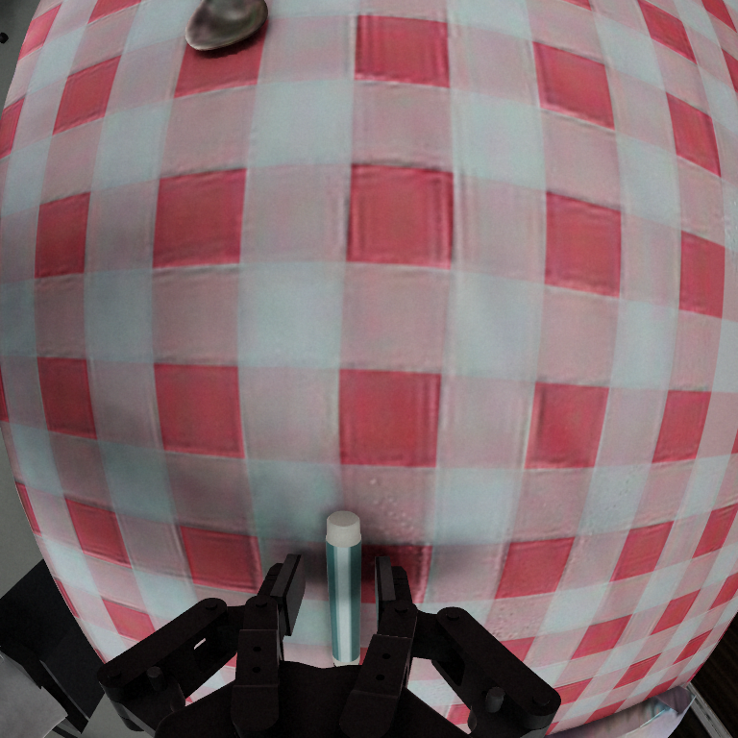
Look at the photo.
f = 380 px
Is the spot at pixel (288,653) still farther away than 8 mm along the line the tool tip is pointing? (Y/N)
Y
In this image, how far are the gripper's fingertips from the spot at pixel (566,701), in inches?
Around 10.4 in to the spot at pixel (566,701).
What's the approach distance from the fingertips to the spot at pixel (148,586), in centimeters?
About 1.3 cm along the axis.
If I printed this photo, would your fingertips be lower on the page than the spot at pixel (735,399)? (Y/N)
Y.
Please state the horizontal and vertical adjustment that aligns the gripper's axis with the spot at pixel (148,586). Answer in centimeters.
The in-plane displacement from the gripper axis to the spot at pixel (148,586) amounts to 11.7 cm to the left and 3.3 cm down.
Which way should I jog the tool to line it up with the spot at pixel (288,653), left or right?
Left, as far as I can tell.
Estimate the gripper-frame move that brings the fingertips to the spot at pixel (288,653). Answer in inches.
The fingertips will meet the spot at pixel (288,653) after a gripper-frame move of 1.4 in to the left, 3.0 in down and 0.8 in forward.
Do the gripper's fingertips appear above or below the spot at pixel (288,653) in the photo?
The gripper's fingertips appear above the spot at pixel (288,653) in the photo.
